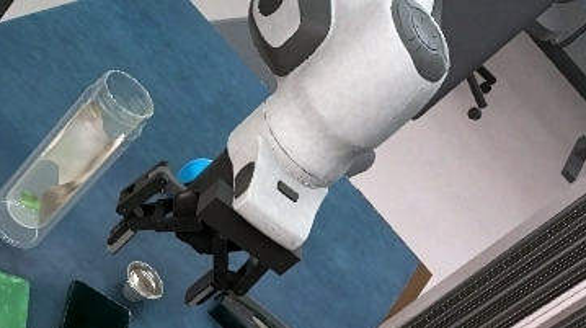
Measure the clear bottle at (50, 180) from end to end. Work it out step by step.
Physical size ≈ 20.4 cm
Edge pixels: (0, 237), (138, 83)
Size in pixels = √((138 - 0)² + (237 - 83)²) = 207 px
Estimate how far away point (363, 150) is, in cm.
77.6
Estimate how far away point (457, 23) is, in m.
2.08
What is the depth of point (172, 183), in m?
0.86
